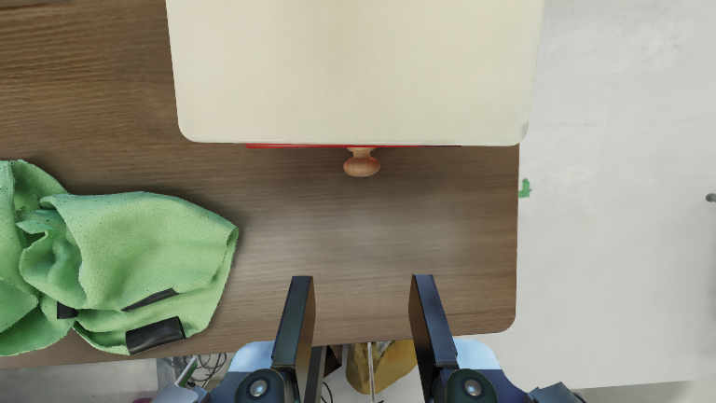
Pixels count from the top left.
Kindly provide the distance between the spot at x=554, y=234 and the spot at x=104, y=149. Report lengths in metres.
1.143 m.
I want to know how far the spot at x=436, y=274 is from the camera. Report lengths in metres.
0.257 m.
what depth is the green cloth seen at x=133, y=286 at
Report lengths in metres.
0.245 m.
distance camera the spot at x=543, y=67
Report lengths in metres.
0.899 m.
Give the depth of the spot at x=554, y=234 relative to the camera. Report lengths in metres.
0.991 m.
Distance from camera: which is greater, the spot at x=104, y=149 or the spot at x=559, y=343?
The spot at x=559, y=343.
